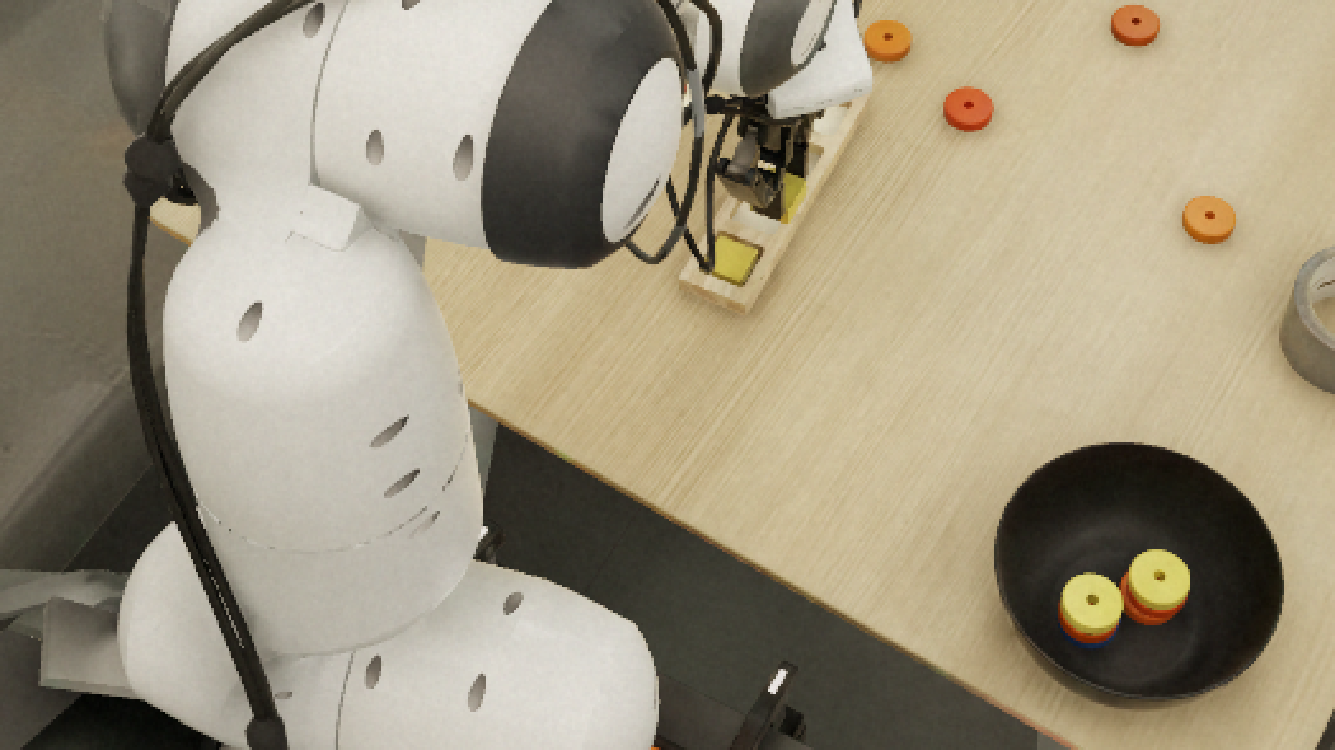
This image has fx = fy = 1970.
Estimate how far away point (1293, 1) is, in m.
1.547
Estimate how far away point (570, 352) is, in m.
1.357
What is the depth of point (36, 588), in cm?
131.8
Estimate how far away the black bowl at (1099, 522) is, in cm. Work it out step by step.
Actual size ≈ 16.8 cm
Edges: (1033, 473), (1238, 677)
Size in the image = √((1238 - 1033)² + (677 - 473)²) = 289 px
Distance from the camera = focal length × actual size / size in the image = 1970 × 16.8 / 289 = 114.5 cm
